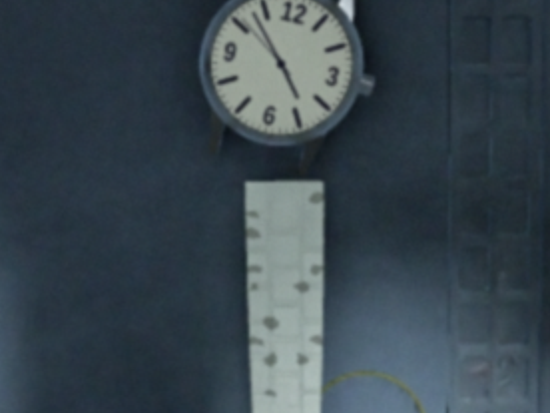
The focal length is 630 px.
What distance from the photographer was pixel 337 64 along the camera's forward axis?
132mm

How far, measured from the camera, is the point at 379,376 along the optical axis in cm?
15.1

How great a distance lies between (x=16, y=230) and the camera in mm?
148

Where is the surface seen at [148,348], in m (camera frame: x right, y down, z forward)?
(-0.030, 0.032, 0.153)

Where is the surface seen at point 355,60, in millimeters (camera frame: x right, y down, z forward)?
(17, -31, 131)

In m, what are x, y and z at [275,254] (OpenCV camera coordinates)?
(0.000, 0.010, 0.139)

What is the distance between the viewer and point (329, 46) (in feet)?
0.431

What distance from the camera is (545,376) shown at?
15.4 cm

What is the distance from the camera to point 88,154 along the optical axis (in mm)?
145

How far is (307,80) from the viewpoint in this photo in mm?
133

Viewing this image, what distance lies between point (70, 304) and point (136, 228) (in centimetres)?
2.4

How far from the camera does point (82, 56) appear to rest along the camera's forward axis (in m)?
0.141

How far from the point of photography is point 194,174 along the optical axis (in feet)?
0.477
